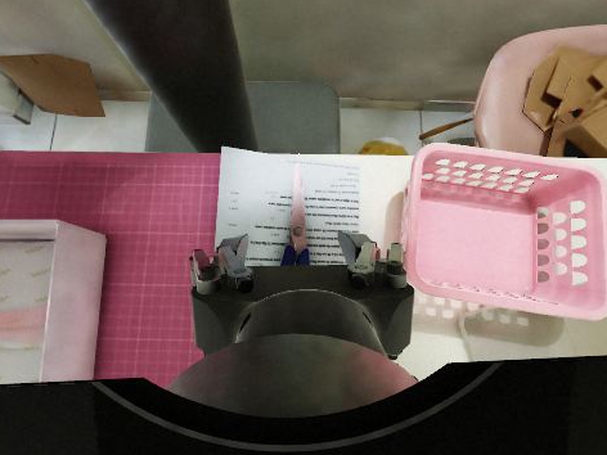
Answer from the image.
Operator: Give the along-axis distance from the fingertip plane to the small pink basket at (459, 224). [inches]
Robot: 2.5 inches
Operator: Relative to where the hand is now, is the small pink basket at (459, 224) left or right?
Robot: right
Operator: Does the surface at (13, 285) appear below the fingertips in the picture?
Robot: yes
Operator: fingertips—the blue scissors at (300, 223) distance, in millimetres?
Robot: 57 millimetres
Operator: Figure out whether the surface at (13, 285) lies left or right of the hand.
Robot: left
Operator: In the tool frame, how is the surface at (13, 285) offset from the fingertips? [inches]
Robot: left by 9.9 inches, down by 2.1 inches, forward by 0.7 inches
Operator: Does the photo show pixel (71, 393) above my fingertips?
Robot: no
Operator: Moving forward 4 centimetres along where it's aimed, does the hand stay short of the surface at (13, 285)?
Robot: no
